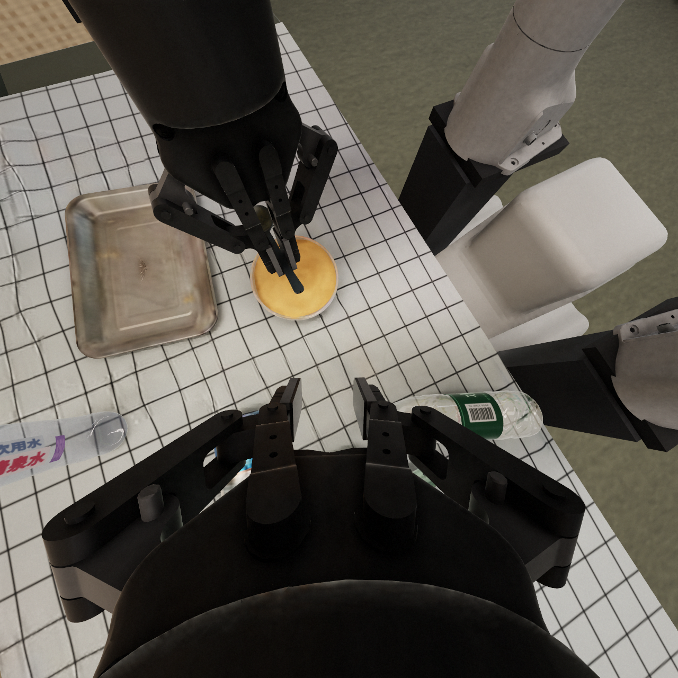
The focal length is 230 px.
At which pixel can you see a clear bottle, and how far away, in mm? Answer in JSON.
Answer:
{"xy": [27, 446], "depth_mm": 203}

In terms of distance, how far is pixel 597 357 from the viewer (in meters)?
0.365

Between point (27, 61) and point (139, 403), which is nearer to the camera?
point (139, 403)

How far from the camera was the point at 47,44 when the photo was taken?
0.587 meters

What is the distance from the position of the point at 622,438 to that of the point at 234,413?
0.582 meters

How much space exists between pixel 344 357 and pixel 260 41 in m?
0.298

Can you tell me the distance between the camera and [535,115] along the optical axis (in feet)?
1.126

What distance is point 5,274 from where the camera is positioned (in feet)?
1.114

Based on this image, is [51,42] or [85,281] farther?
[51,42]

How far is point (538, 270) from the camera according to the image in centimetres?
43.5

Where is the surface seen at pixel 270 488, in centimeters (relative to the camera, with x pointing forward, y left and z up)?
(5.5, 1.6, -3.5)

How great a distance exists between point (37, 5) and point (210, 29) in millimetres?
1032

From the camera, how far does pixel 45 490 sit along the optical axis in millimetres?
293

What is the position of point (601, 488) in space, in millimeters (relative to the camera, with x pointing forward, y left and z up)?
(1040, -1170, -664)

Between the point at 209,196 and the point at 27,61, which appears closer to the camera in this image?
the point at 209,196

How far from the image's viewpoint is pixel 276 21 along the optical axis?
47.2cm

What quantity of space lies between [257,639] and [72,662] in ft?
1.675

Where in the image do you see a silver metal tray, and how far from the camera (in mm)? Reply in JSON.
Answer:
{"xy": [140, 276], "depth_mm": 351}

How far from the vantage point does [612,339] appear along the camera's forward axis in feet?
1.198
